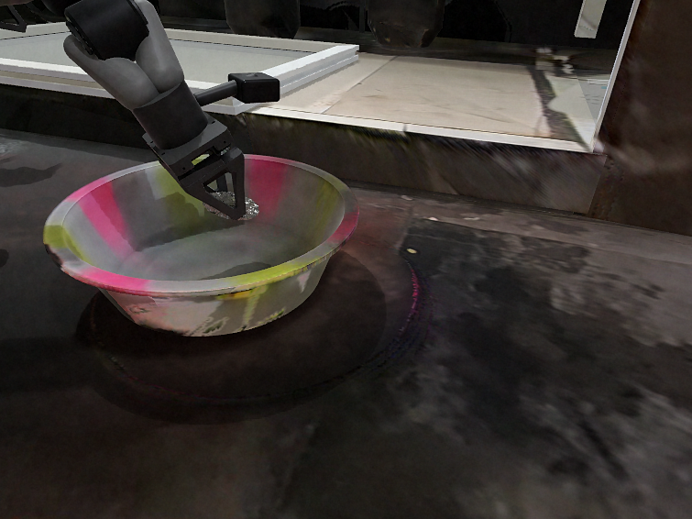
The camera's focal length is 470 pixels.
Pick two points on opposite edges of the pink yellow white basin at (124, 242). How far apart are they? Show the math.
Actual size ≈ 26.9 cm
Opposite edges: (50, 258), (351, 235)
Size in the image = √((351 - 50)² + (258 - 235)²) = 302 px
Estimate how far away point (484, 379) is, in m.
0.440
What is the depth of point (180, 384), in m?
0.421
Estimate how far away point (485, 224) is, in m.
0.708
